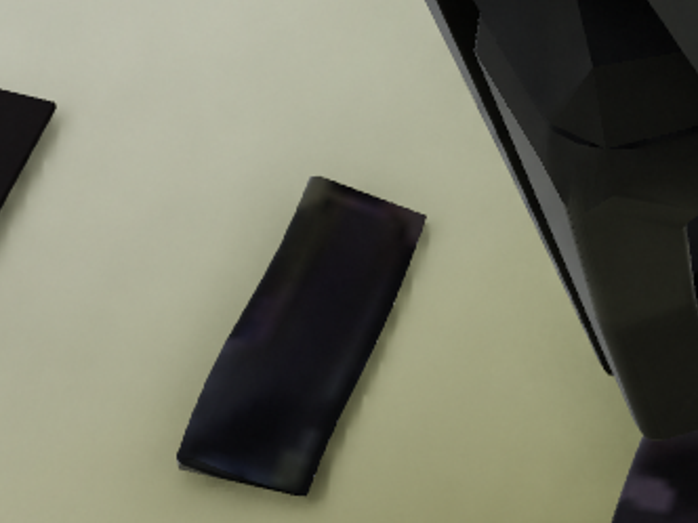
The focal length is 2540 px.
Tell me how far into the scene the spot at <289, 250> sits, measured from the camera. In mm, please. Number only. Answer: 311
What depth would a depth sensor at the camera report for the spot at <64, 97>? In mm, please. Number only. Answer: 333
i need the depth for the spot at <297, 137>
In mm, please. Number only. Answer: 329
Tell me the distance from the camera to the spot at <499, 139>. In mm, please. Number only. Answer: 254
distance camera the spot at <585, 419>
In mm, please. Number only. Answer: 300
Calculate the distance from the spot at <289, 250> to the spot at <64, 97>. In mm, please. Number only. Answer: 42
Taking 700 millimetres as the threshold, is the spot at <518, 358> beyond it from the camera? Answer: No
Distance of the spot at <499, 454> from the lens? In mm, please. Number only. Answer: 296
